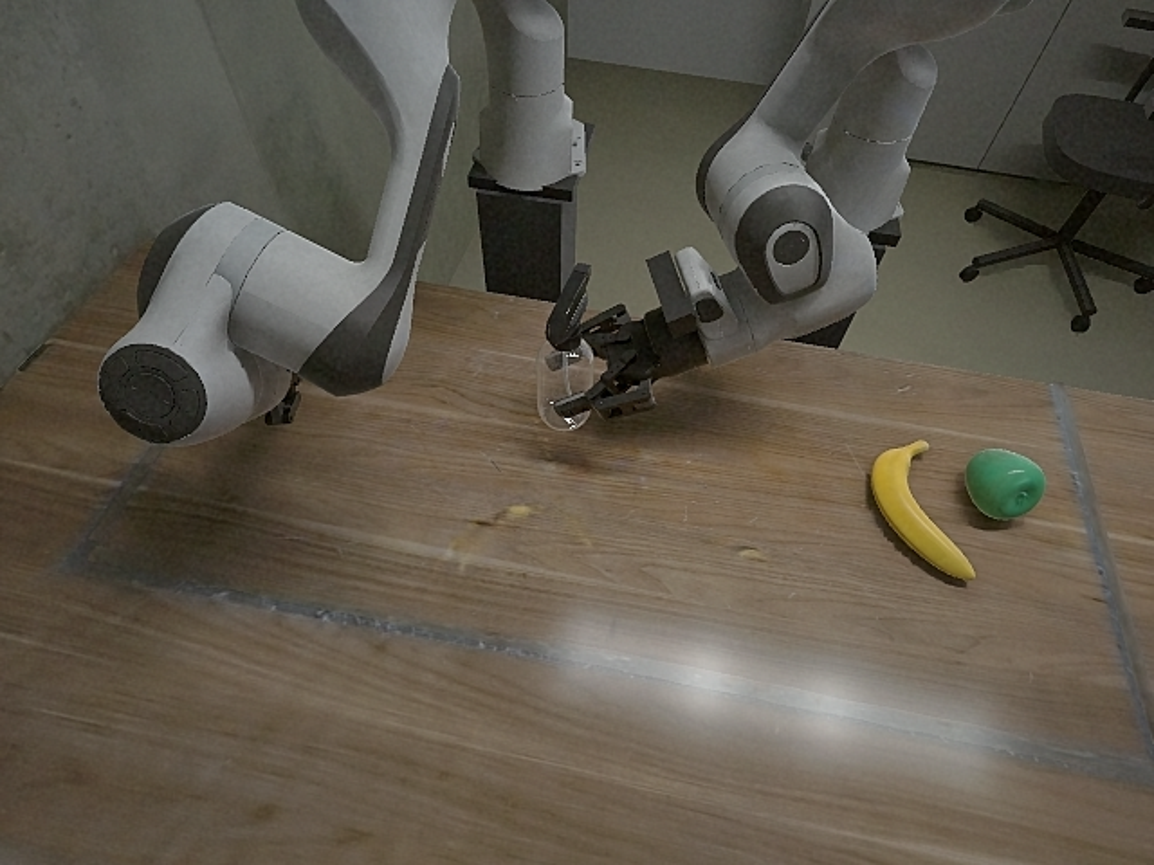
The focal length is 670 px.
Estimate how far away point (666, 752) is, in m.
0.586
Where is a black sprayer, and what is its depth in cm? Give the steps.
Position in the image: (568, 323)
Opposite edges: (560, 350), (573, 268)
Size in the image = sqrt((573 - 560)^2 + (350 - 268)^2) = 83 px
Physical size: about 8.2 cm
Distance from the camera = focal length * physical size / size in the image = 670 * 8.2 / 83 = 66.2 cm
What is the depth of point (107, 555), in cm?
68.1
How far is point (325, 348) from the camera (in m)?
0.484
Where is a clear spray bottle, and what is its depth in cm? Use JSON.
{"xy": [565, 379], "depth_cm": 69.2}
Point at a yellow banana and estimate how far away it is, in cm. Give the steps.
Position in the image: (934, 546)
Opposite edges: (893, 448), (936, 567)
Size in the image = sqrt((936 - 893)^2 + (567 - 448)^2) = 127 px
Physical size: about 13.8 cm
Distance from the camera = focal length * physical size / size in the image = 670 * 13.8 / 127 = 72.8 cm
